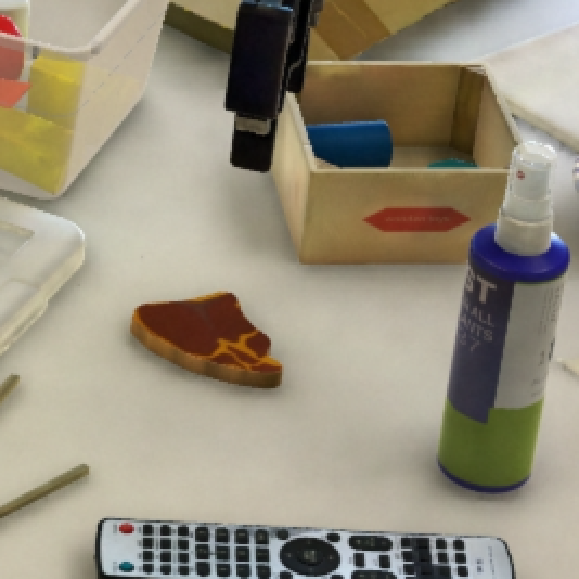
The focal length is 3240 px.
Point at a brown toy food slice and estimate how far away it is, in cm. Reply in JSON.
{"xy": [198, 348], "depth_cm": 176.0}
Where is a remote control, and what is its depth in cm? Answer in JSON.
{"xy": [168, 560], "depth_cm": 158.0}
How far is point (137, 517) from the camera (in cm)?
164.3
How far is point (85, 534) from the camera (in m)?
1.627
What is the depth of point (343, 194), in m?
1.839
